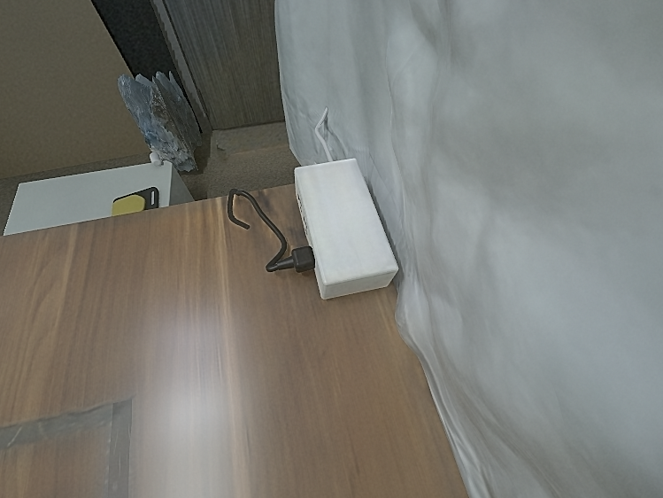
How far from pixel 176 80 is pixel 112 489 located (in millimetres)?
1529

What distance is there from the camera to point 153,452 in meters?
0.23

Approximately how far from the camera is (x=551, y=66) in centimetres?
11.0

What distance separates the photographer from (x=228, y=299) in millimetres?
297

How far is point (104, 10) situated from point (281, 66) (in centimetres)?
110.7

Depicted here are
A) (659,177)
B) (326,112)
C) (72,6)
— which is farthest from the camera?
(72,6)

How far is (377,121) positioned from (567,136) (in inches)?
8.63

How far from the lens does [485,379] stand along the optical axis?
0.549 feet

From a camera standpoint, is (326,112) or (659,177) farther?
(326,112)

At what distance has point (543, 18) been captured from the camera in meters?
0.11

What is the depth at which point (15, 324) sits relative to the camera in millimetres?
271

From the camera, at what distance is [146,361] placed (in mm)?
264

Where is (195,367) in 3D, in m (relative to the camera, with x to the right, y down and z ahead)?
(-0.130, 0.110, 0.265)

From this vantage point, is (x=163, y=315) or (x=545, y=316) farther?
(x=163, y=315)

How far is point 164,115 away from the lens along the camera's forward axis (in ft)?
3.73

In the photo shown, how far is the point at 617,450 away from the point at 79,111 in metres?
1.81

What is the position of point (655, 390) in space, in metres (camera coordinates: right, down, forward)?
(0.094, 0.042, 0.096)
